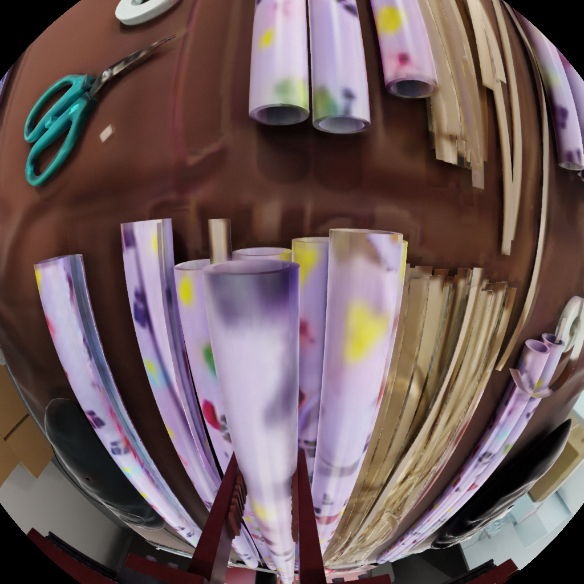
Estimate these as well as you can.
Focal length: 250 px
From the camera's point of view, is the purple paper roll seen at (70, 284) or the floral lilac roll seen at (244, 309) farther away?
The purple paper roll.
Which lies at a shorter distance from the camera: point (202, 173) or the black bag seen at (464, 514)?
Point (202, 173).
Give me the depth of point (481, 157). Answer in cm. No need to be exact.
10cm.
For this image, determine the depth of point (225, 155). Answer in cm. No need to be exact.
12cm.
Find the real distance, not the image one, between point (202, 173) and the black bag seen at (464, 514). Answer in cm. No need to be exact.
58cm.
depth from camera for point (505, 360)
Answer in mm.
146mm.
